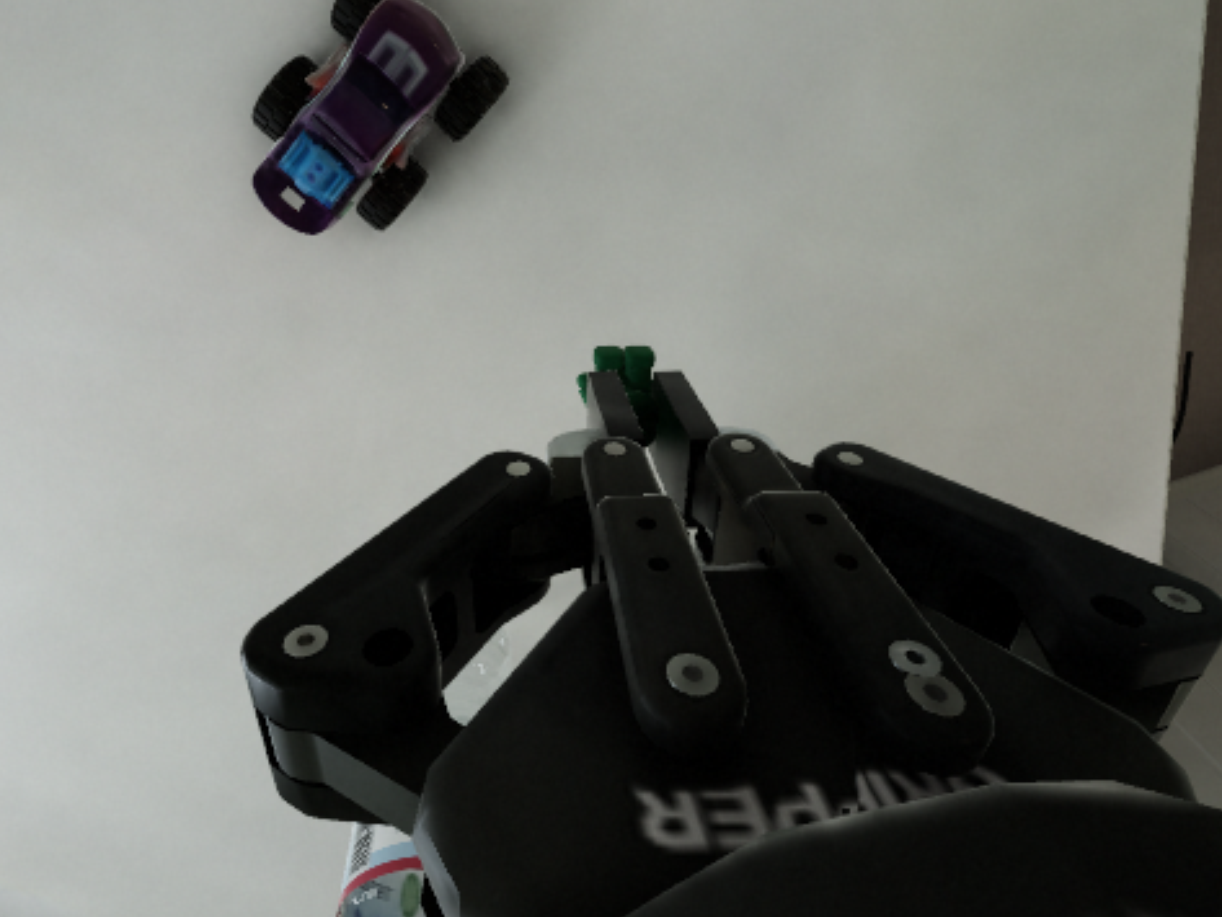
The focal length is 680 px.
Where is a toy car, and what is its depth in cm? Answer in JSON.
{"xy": [344, 104], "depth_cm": 19.1}
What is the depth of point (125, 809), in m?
0.412
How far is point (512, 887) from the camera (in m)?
0.060
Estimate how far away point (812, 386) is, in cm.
30.3
